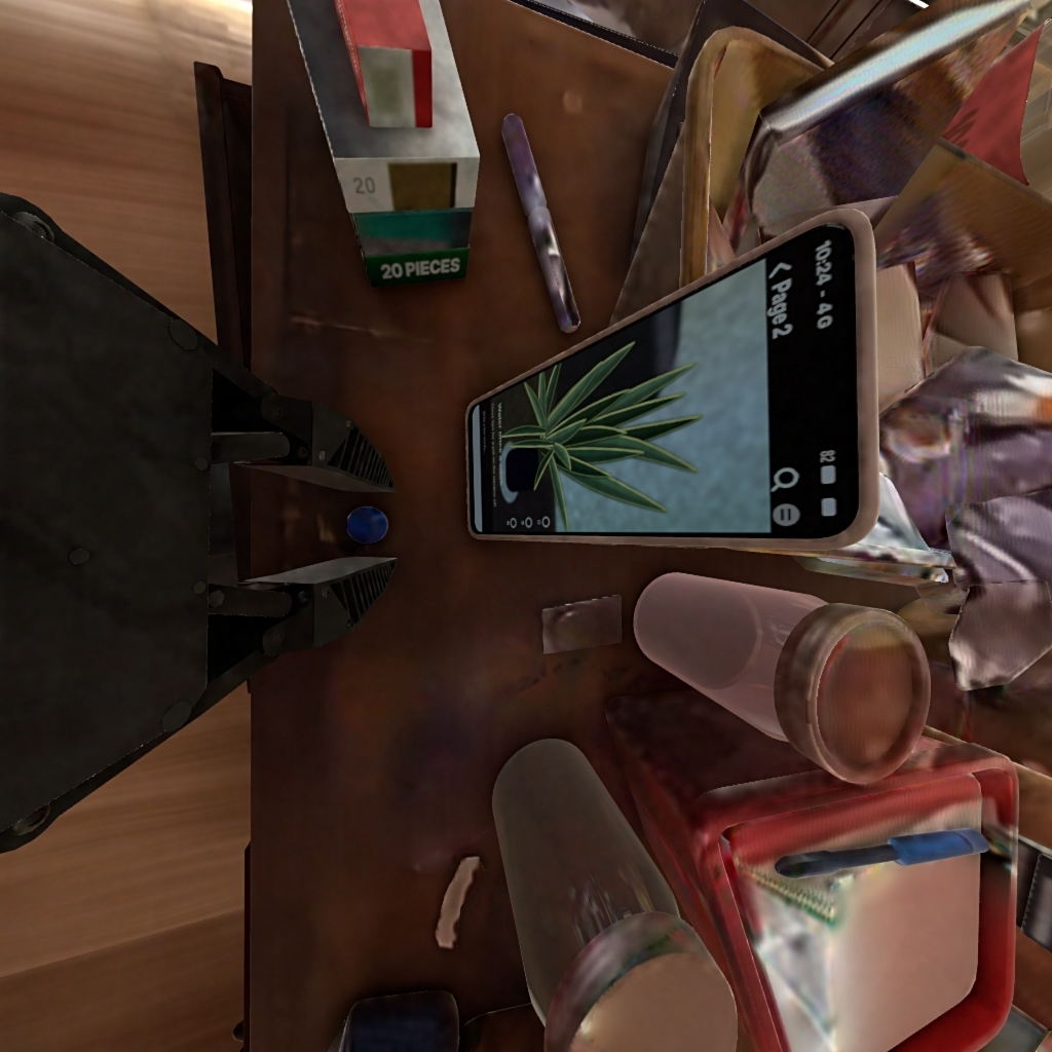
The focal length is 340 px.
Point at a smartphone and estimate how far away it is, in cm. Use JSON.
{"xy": [748, 367], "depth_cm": 9.1}
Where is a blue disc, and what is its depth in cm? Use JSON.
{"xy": [359, 524], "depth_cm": 18.2}
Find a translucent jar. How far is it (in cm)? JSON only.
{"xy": [690, 612], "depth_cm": 18.2}
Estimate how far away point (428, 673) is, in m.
0.199
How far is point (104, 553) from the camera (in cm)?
5.3
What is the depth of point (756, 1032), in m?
0.123
